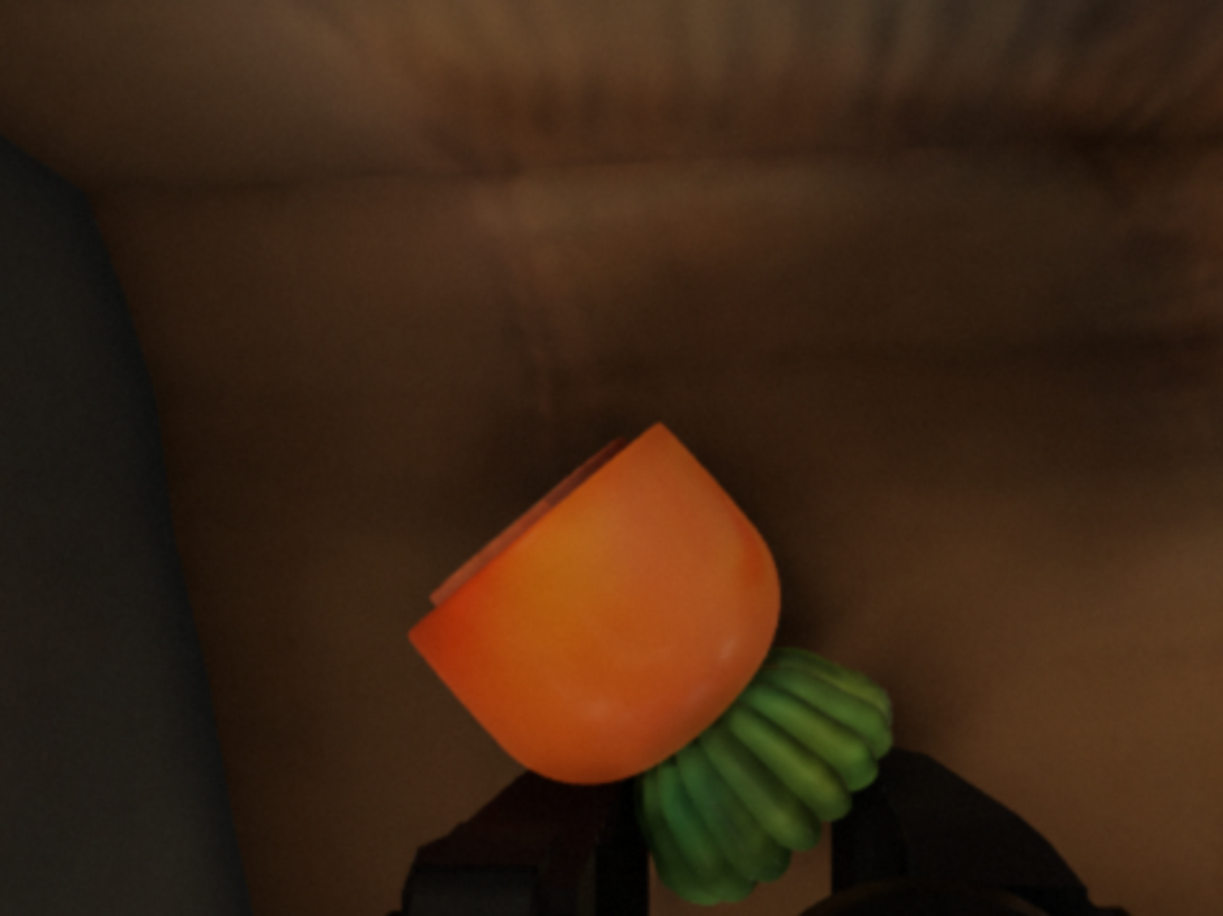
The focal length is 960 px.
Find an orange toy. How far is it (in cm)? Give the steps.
Pixel: (630, 543)
Edge pixels: (522, 514), (809, 849)
Apparent span = sqrt((809 - 522)**2 + (849 - 514)**2) = 441 px
True span ~ 4.3 cm
Distance = focal length * true span / apparent span = 960 * 4.3 / 441 = 9.4 cm
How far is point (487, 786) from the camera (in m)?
0.138
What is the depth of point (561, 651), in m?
0.089
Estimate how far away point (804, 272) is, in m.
0.120
